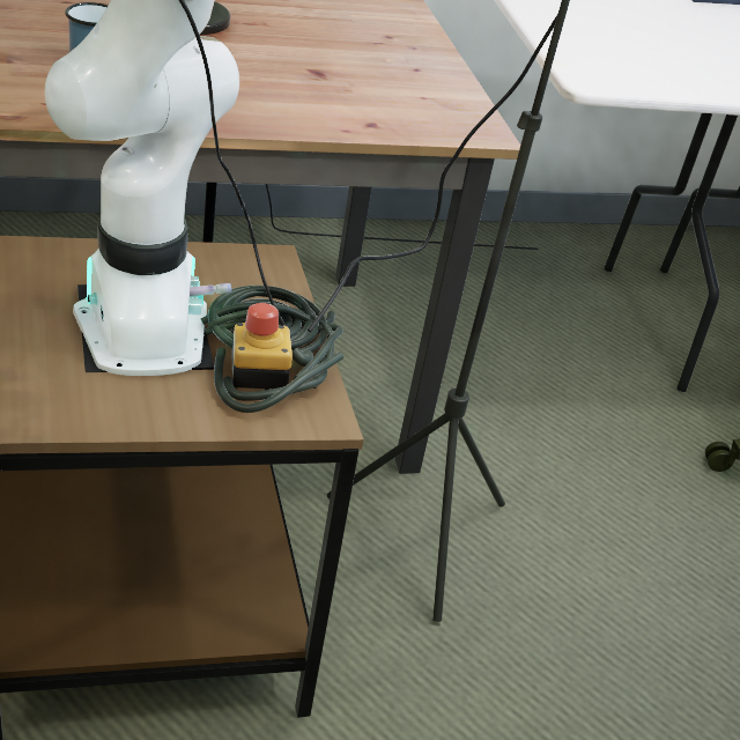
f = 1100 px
**Question:** Is point <461, 517> nearer the camera than the emergency stop button seen at <265, 359> is?
A: Yes
B: No
**Answer:** B

**Question:** From where the camera stands, is point <636, 327> or the office chair seen at <727, 458> closer?
A: the office chair seen at <727, 458>
B: point <636, 327>
**Answer:** A

**Question:** Determine whether the white table seen at <618, 39> is positioned at a distance of less than 3.5m from the camera.
A: Yes
B: No
**Answer:** A

**Question:** How far off is point <217, 528> from whoever took this picture?
A: 4.0m
B: 1.9m
C: 8.8m
**Answer:** B

**Question:** Out of point <140, 119> and point <64, 738>, which one is the farther away?
A: point <140, 119>
B: point <64, 738>
**Answer:** B

**Question:** Give the 3D distance separating the emergency stop button seen at <265, 359> and the office chair seen at <727, 458>.
A: 3.0m
B: 2.0m
C: 4.5m
D: 1.3m
**Answer:** D

